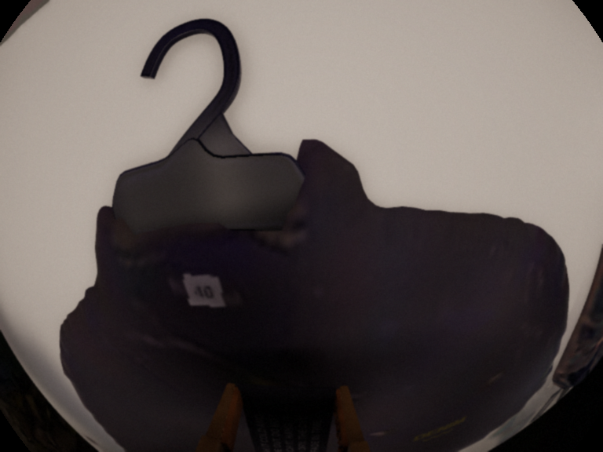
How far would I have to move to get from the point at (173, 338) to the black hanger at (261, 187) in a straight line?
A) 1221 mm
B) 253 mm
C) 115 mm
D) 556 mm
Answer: C
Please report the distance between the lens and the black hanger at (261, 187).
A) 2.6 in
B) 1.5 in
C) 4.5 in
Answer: C
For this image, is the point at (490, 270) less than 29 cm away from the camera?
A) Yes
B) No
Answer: A
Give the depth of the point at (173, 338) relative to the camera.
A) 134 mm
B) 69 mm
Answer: A
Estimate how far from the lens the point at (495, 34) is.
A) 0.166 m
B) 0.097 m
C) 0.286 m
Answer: B
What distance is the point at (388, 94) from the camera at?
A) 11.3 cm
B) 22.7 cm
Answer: A
